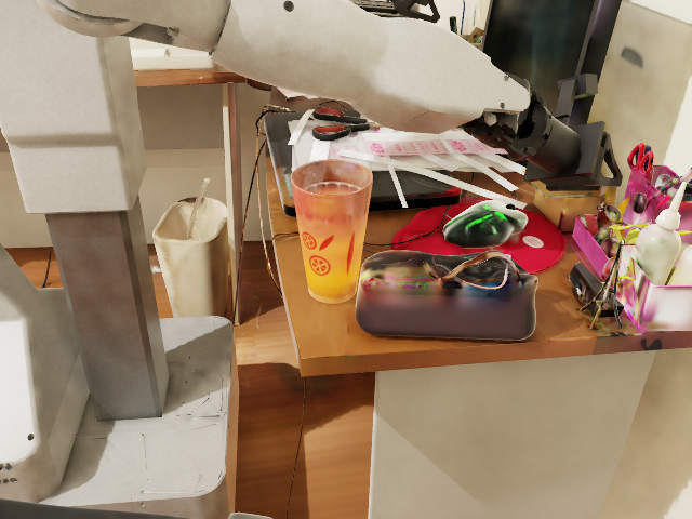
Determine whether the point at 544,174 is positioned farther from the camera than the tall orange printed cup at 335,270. yes
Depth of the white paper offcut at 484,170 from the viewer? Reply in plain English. It's about 0.998 m away.
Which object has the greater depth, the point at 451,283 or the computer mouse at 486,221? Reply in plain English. That's the computer mouse at 486,221.
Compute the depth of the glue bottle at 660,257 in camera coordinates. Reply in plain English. Maybe 0.710 m.
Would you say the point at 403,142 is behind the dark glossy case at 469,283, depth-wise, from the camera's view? yes
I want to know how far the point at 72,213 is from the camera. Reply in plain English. I'd estimate 1.022 m.
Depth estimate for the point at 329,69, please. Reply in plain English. The camera is 0.638 m from the point at 329,69.
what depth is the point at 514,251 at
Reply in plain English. That's 0.847 m.
